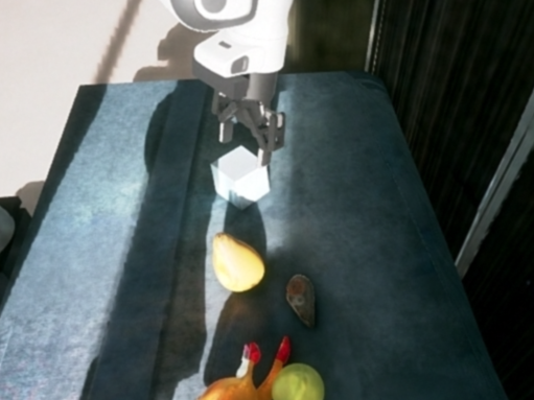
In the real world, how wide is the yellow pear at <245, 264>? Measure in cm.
A gripper closing on the yellow pear at <245, 264> needs an opening of about 8.4 cm.

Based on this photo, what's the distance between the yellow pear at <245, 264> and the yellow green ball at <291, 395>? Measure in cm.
The distance of the yellow pear at <245, 264> from the yellow green ball at <291, 395> is about 20.7 cm.

